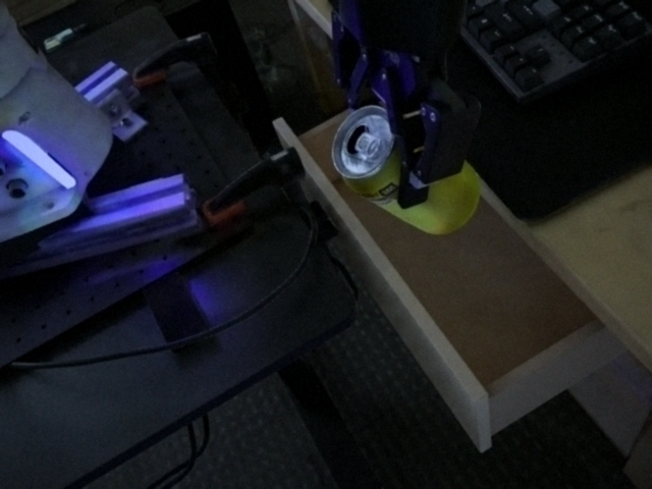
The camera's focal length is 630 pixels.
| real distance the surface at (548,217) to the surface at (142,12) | 65.1 centimeters. |
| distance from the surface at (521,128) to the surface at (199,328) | 33.5 centimeters. |
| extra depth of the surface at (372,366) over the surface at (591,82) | 72.2 centimeters. |
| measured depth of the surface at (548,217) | 50.9 centimeters. |
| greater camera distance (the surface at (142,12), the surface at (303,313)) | The surface at (142,12). |
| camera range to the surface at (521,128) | 56.1 centimeters. |
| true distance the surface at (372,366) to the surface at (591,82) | 83.8 centimeters. |
